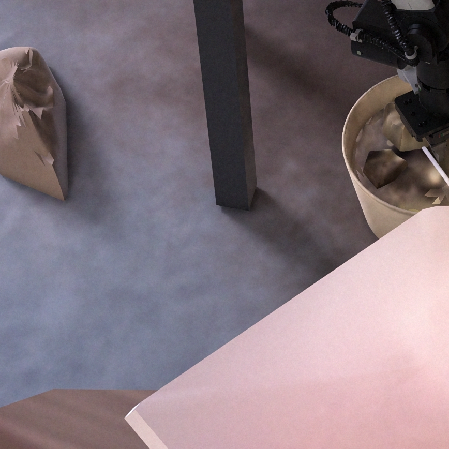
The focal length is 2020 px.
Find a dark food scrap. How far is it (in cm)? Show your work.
Position in the image: (382, 167)
Edge pixels: (367, 155), (396, 178)
Size in the image = √((396 - 367)² + (178 - 155)²) = 37 px
True size ≈ 4.6 cm
Depth = focal length · true size / size in the image = 2020 · 4.6 / 37 = 251.1 cm
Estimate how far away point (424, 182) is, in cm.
242.6
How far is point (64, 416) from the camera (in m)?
2.10
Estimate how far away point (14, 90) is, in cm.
252.5
